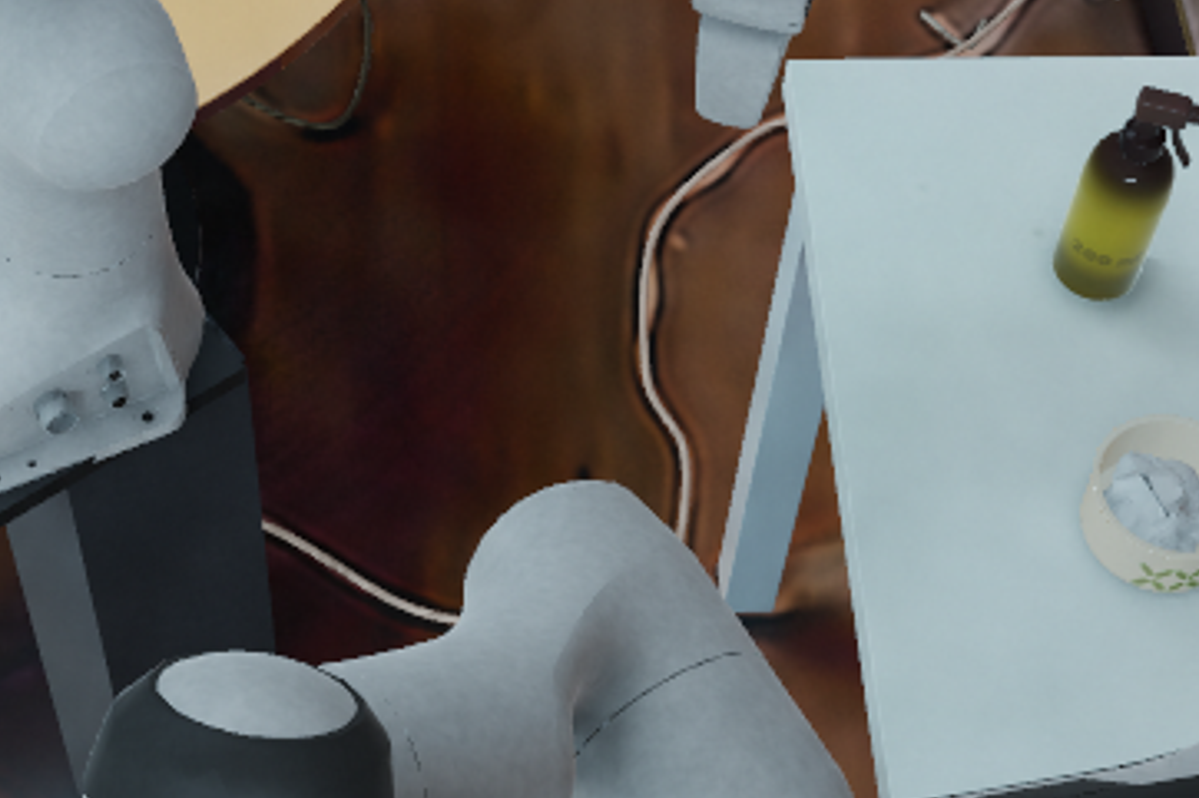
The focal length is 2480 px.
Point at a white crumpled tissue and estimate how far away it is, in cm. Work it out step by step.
Position in the image: (1174, 518)
Edges: (1145, 539), (1183, 463)
Apparent span = sqrt((1183 - 1145)^2 + (539 - 463)^2) = 85 px
True span ≈ 5.6 cm
Depth = focal length * true span / apparent span = 2480 * 5.6 / 85 = 163.4 cm
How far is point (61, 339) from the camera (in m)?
1.52
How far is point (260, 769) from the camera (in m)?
0.79
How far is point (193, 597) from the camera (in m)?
1.83
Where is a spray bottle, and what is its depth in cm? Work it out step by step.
Position in the image: (1124, 206)
Edges: (1080, 171), (1165, 210)
Apparent span = sqrt((1165 - 1080)^2 + (210 - 171)^2) = 94 px
True span ≈ 6.1 cm
Depth = focal length * true span / apparent span = 2480 * 6.1 / 94 = 160.9 cm
